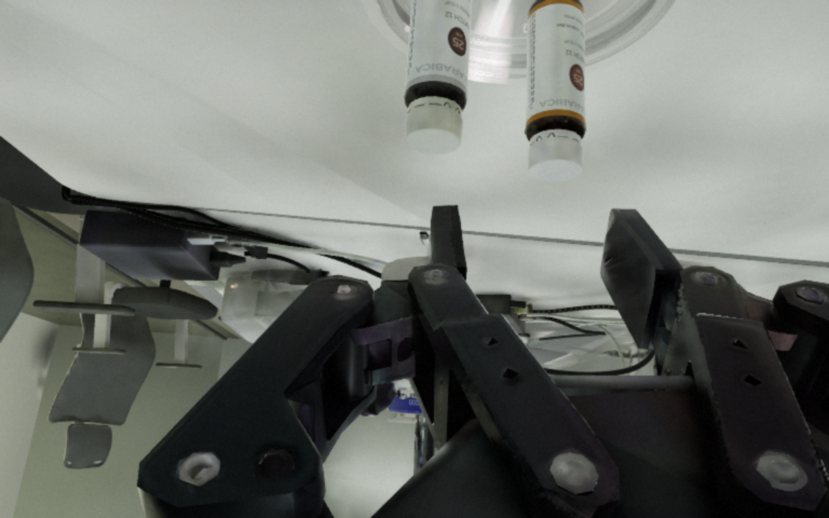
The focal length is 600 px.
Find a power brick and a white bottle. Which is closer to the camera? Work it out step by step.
Power brick: at (153, 256), depth ≈ 60.0 cm
White bottle: at (447, 66), depth ≈ 22.2 cm
Depths: 22.2 < 60.0
Closer: white bottle
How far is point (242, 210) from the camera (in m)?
0.56
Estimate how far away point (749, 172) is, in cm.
40.9
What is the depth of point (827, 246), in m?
0.54
